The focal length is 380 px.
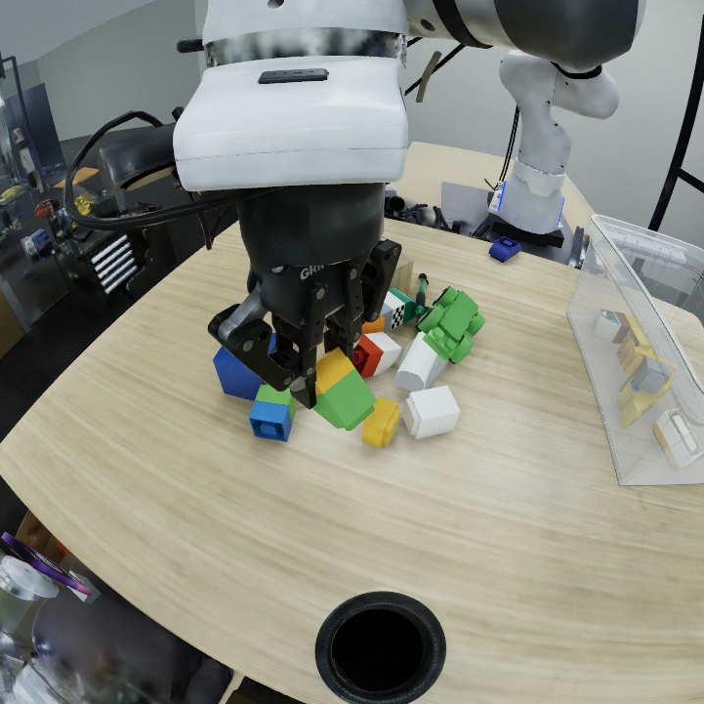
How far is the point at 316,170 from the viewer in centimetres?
8.7

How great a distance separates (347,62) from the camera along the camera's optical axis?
100 mm

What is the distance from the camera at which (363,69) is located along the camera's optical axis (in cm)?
9.6

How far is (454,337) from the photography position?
1.277 ft

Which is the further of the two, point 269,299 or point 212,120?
point 269,299

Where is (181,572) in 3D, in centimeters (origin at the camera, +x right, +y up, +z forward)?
(-13.5, -17.6, 24.4)

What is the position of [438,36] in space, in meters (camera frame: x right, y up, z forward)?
(0.049, 0.172, 0.153)

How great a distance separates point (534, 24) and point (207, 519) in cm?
38.3

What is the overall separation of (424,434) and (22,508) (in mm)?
1629

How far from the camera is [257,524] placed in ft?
0.919

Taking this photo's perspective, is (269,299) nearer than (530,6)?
No

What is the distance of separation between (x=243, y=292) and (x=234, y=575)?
1.186 feet

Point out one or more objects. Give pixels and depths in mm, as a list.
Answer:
- small yellow block (385, 424): 317 mm
- white toy brick (437, 417): 324 mm
- green toy car (452, 326): 396 mm

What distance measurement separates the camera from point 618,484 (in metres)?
0.300

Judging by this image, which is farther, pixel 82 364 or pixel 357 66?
pixel 82 364

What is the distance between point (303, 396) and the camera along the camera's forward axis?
0.262 meters

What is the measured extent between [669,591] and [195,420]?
49.6 centimetres

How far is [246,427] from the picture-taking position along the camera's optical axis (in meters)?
0.348
